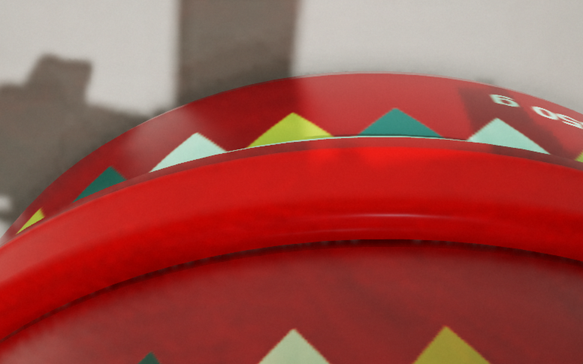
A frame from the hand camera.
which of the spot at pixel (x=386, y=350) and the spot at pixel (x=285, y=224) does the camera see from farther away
The spot at pixel (x=285, y=224)
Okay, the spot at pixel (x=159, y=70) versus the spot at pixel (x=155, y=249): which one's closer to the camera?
The spot at pixel (x=155, y=249)
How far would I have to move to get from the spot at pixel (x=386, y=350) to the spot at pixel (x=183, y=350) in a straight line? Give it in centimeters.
2.7 cm
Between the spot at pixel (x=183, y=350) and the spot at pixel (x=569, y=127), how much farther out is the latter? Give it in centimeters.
6.0 cm
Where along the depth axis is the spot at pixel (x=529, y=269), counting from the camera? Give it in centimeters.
13.1 cm
